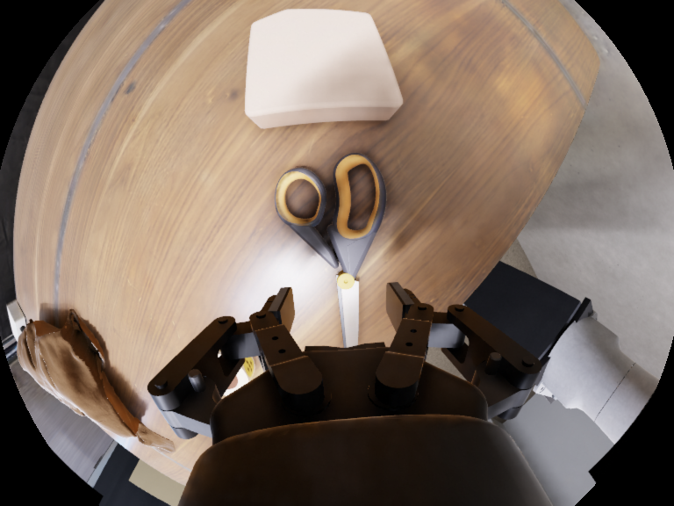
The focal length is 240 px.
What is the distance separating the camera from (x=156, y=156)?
17.5 cm

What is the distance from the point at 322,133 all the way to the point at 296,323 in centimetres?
17.4

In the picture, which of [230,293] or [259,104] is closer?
[259,104]

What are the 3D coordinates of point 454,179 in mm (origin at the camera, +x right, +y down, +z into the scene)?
(107, -67, 194)

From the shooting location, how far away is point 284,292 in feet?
0.458

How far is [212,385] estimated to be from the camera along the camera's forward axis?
0.069m

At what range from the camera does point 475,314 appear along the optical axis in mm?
97

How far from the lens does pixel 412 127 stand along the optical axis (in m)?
0.182

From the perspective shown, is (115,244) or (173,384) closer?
(173,384)

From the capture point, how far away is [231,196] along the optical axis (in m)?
0.190

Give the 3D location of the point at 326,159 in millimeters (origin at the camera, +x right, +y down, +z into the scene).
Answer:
(-9, -77, 187)

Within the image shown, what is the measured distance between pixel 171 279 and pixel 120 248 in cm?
8.4

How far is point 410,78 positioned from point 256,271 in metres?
0.227

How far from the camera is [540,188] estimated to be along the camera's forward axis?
19.8cm

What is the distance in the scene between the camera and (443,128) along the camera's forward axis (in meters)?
0.182

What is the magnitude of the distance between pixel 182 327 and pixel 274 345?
0.698 feet

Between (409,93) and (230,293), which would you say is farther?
(230,293)
